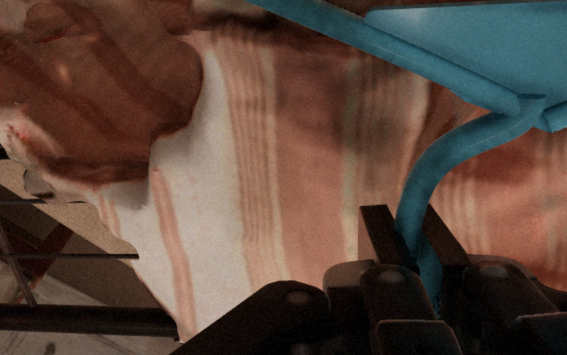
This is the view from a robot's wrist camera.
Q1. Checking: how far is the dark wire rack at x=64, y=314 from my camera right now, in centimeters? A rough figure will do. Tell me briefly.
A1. In this image, the depth of the dark wire rack at x=64, y=314 is roughly 33 cm.

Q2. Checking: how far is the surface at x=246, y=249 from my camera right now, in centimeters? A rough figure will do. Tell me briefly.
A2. In this image, the depth of the surface at x=246, y=249 is roughly 25 cm.

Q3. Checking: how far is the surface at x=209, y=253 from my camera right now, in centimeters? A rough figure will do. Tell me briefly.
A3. In this image, the depth of the surface at x=209, y=253 is roughly 26 cm.

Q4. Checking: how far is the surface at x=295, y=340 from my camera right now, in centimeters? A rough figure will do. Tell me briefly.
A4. In this image, the depth of the surface at x=295, y=340 is roughly 11 cm.

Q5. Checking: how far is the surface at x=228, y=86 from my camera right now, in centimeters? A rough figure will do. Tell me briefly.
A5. In this image, the depth of the surface at x=228, y=86 is roughly 20 cm.

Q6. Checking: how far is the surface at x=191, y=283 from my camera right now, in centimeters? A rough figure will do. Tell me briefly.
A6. In this image, the depth of the surface at x=191, y=283 is roughly 28 cm.

